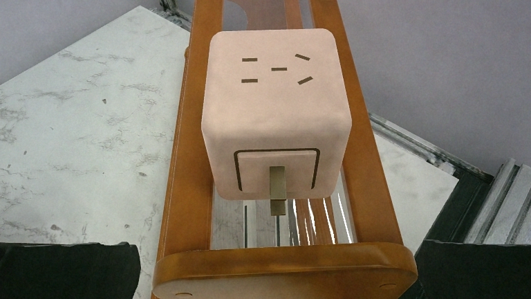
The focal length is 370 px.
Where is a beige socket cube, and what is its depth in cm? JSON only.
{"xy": [252, 147], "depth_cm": 14.1}
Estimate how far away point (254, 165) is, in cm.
14.7
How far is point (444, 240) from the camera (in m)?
0.478
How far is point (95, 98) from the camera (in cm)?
62.9
